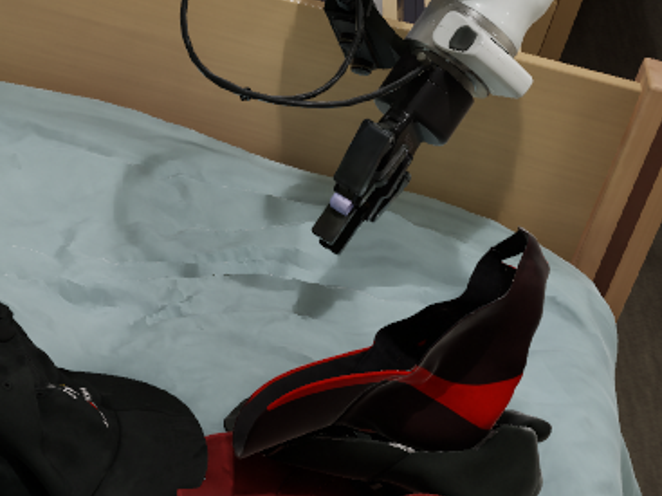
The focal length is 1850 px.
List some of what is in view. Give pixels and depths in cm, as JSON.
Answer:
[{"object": "black cap", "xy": [47, 413], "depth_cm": 136.7}]

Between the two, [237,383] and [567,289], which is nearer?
[237,383]

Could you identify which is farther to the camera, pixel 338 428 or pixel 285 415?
pixel 338 428

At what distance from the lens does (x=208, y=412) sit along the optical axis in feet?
4.907

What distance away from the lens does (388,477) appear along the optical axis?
1424 mm

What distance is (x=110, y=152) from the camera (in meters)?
1.754

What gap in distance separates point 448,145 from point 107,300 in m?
0.428

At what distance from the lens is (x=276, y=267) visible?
1.681m

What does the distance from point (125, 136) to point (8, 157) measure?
0.408 feet

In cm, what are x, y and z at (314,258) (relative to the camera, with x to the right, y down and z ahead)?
(-1.5, 1.0, 170.9)

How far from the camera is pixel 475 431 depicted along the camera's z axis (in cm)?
141.6

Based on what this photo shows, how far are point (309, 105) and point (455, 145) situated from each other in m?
0.394

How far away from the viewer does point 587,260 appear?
189.0cm

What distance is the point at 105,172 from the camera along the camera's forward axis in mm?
1728

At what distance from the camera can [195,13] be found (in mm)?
1778

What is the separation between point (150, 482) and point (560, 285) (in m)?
0.528

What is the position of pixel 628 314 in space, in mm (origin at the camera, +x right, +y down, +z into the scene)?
(528, 119, 3327)

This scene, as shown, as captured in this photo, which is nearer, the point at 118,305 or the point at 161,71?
the point at 118,305
